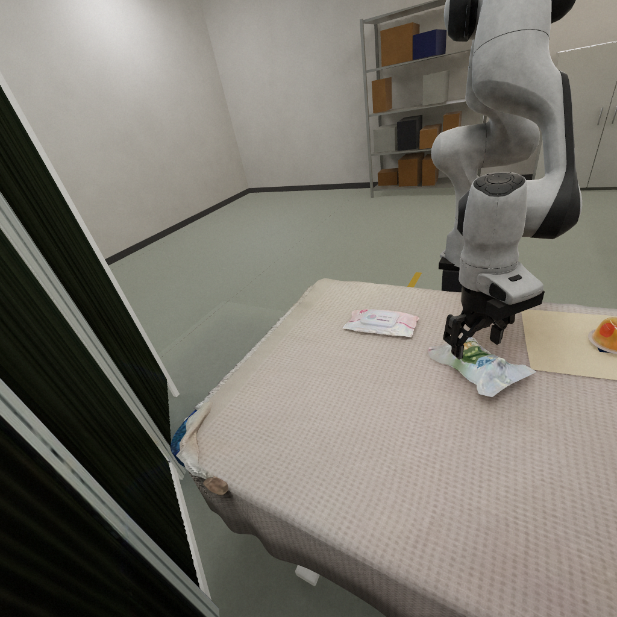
am i right that point (494,156) is further from camera than the silver snack bag at (498,370)
1: No 2: Yes
2
Is point (505,379) less than 30 centimeters out from the lens?
1: Yes 2: No
2
I need to know which of point (538,363) and point (568,176) is farther from the camera.
1: point (568,176) 2: point (538,363)
2
Now determine: point (520,201) or point (565,344), which is farther from the camera?
1: point (520,201) 2: point (565,344)
2
Depth estimate for point (463,373), please.
1: 68.4 centimeters 2: 7.3 centimeters 3: 32.4 centimeters 4: 15.4 centimeters
1
how far apart point (565,344) and the silver snack bag at (498,370)
1: 19.9 centimeters 2: 11.8 centimeters
1
